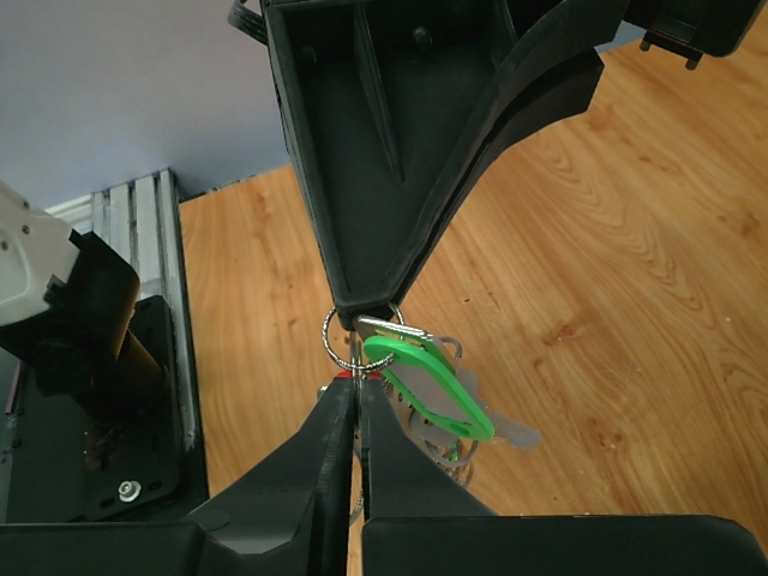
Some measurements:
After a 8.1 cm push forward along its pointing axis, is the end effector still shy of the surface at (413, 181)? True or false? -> False.
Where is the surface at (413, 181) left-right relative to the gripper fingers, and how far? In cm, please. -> Right 1.4 cm.
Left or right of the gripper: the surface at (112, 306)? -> Left.
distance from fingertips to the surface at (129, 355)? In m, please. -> 0.381 m.
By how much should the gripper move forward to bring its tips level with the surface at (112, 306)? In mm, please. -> 194 mm.
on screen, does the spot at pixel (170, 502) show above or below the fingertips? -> Below.
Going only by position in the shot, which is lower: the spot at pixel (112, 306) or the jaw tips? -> The jaw tips.
